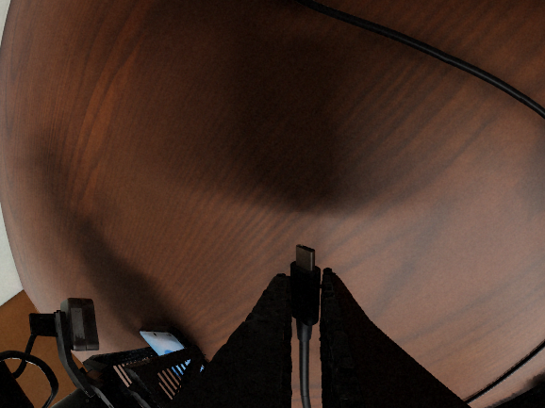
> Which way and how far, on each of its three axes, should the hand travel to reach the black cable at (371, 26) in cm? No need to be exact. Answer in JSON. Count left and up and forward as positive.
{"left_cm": -2, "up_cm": 9, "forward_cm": 4}
